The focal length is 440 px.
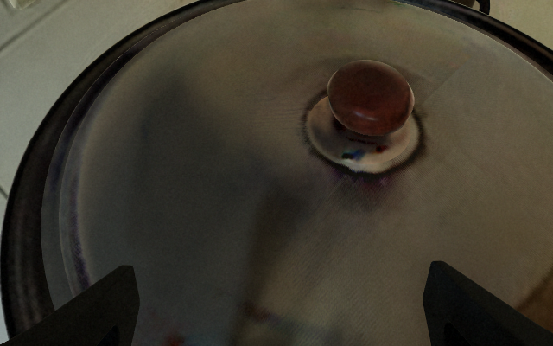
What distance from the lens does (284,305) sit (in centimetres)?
17.9

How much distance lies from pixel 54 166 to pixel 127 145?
0.05m

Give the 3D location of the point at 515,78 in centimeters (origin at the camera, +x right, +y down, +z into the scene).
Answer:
(14.5, -5.7, 26.5)

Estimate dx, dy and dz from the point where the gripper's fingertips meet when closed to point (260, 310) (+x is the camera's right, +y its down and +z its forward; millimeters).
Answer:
(-8, 28, 65)

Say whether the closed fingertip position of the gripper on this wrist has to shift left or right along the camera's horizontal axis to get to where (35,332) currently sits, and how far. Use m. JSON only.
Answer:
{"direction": "left", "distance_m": 0.044}

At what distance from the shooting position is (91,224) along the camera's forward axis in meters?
0.21

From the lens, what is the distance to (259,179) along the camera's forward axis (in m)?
0.20

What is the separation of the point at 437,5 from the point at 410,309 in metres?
0.26

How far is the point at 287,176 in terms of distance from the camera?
20.5 centimetres

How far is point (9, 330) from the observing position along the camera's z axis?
0.18 meters

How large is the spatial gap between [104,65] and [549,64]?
306mm

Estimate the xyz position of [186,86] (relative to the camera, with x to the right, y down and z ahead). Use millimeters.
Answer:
(-51, -49, 245)

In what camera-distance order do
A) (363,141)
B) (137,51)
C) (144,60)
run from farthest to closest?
(137,51) → (144,60) → (363,141)

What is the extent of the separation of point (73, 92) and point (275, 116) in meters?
0.14

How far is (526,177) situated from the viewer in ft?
0.71

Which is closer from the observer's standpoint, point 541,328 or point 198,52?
point 541,328

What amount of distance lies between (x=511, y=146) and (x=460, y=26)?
11.5 cm

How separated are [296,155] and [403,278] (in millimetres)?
73

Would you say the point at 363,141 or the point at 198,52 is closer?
the point at 363,141

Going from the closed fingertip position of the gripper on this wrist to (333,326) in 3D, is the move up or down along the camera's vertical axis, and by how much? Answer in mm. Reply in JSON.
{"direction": "down", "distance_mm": 34}

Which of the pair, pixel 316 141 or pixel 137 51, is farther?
pixel 137 51

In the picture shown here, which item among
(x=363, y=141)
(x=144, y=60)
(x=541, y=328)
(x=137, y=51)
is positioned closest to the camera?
(x=541, y=328)

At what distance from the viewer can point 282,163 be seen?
209mm

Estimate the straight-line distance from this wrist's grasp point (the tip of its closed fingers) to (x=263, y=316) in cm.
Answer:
7.1

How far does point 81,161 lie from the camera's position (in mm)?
230

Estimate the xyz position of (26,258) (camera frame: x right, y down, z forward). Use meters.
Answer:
(-0.121, 0.041, 0.212)

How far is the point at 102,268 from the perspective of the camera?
19.6 centimetres
